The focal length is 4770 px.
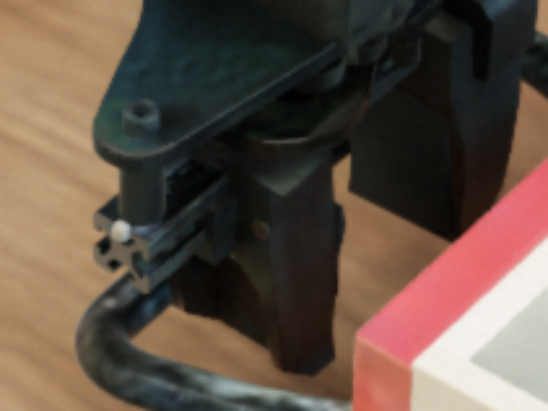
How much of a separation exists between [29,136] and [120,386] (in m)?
0.103

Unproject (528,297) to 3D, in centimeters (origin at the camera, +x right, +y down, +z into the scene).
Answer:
(3.5, 1.3, 65.2)

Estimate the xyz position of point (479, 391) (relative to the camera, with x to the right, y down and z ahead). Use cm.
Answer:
(2.7, 2.5, 63.9)

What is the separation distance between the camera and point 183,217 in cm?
67.9

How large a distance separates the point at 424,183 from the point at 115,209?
71 millimetres

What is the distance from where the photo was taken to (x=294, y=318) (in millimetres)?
706

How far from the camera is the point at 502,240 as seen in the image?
66.1 centimetres

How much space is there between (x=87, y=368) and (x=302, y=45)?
0.064 metres

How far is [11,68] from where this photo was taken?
811mm

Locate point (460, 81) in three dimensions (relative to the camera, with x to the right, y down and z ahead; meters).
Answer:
(0.028, -0.019, 0.717)

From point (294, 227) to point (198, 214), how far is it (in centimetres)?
1.6

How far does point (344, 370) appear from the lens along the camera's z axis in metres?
0.761

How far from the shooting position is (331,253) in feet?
2.312

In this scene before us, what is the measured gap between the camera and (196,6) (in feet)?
2.251

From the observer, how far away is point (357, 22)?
2.236 ft

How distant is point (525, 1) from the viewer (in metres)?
0.714
